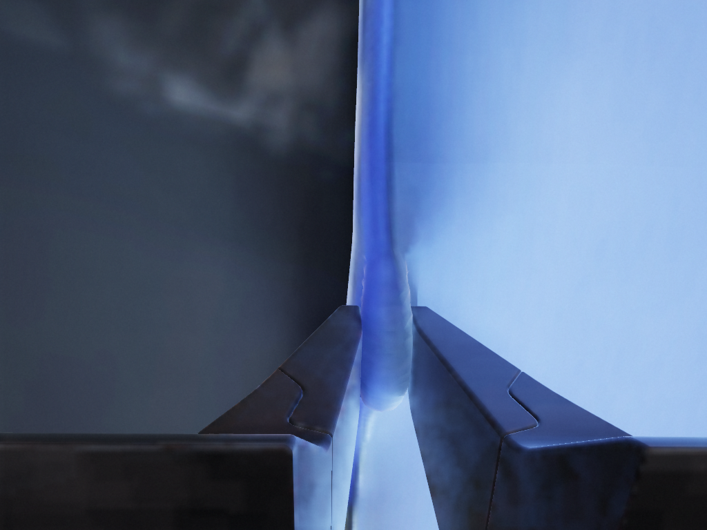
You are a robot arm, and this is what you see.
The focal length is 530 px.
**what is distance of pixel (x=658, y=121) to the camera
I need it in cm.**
approx. 11.0 cm

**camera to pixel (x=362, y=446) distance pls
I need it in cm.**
approx. 14.4 cm

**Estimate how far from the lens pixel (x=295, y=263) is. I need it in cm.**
approx. 14.7 cm

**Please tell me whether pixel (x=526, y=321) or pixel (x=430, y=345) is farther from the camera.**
pixel (x=526, y=321)

